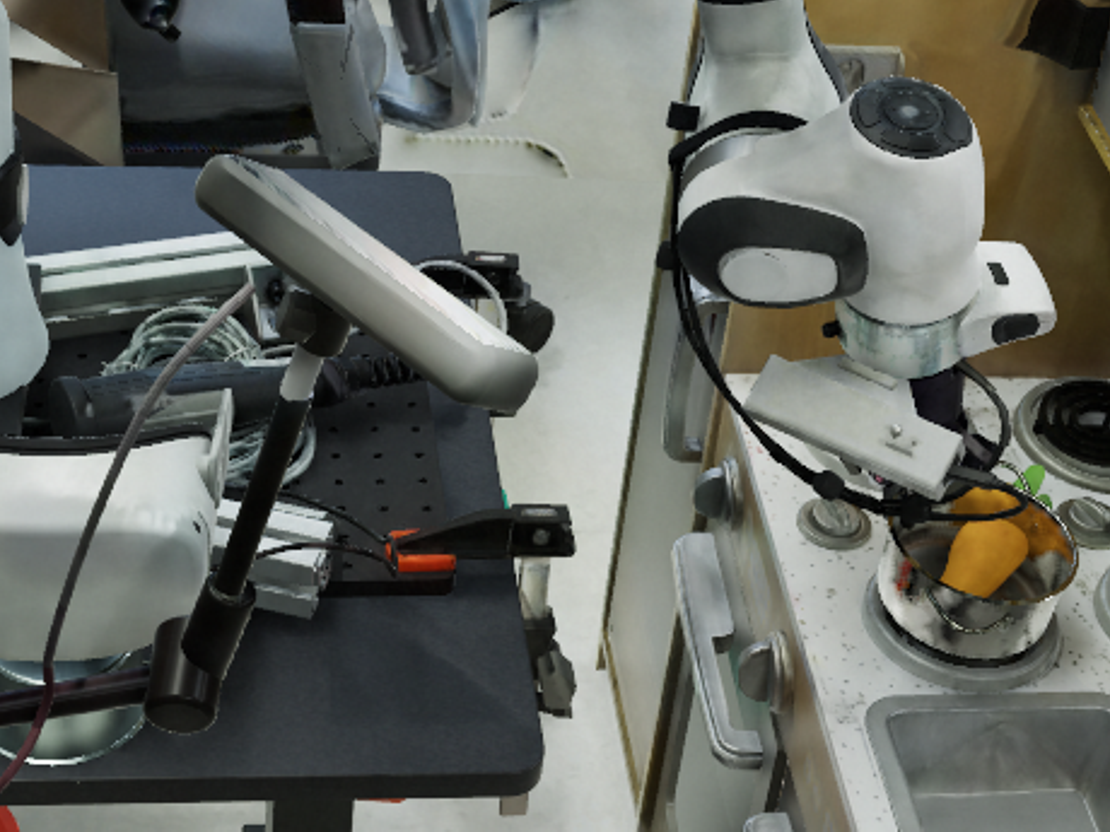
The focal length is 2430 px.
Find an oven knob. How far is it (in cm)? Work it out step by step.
Pixel: (751, 661)
Endpoints: (757, 642), (757, 701)
Span in the image = 701 - 642 = 59 px
Actual span ≈ 4.2 cm
Depth = focal length × actual span / span in the image = 2430 × 4.2 / 59 = 173.0 cm
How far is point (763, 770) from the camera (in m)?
1.709
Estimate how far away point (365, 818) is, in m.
2.201
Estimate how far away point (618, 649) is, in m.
2.297
